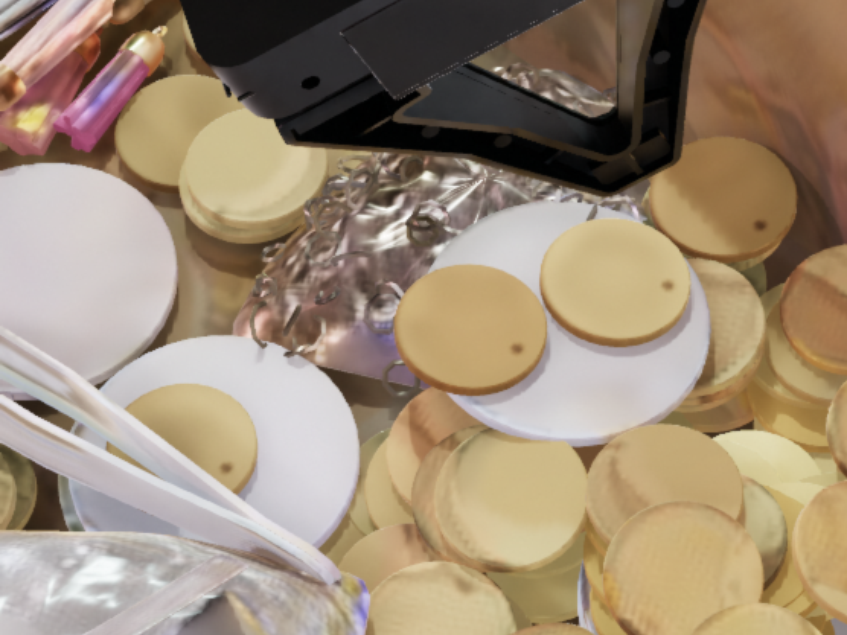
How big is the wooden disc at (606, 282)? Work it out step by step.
Physical span ~ 2.7 cm
Edges: (539, 282), (691, 282)
Apparent span = 691 - 539 = 152 px
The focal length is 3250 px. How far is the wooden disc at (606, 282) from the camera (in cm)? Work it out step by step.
Distance = focal length * physical span / apparent span = 3250 * 2.7 / 152 = 57.7 cm
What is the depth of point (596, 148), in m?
0.476
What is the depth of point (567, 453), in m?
0.556
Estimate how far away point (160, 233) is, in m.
0.603
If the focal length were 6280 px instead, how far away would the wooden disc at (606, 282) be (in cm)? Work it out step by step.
Distance = focal length * physical span / apparent span = 6280 * 2.7 / 152 = 111.6 cm
